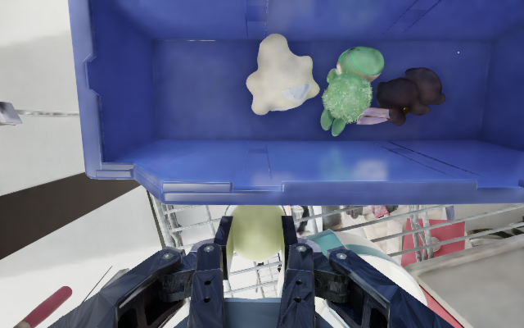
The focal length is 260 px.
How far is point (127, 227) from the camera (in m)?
1.001
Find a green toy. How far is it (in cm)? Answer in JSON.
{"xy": [353, 80], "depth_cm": 22.2}
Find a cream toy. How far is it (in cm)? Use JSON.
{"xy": [280, 90], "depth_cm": 21.9}
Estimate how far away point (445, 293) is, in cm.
23.6
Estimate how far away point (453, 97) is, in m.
0.250
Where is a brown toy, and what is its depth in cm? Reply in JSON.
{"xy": [406, 93], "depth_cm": 21.7}
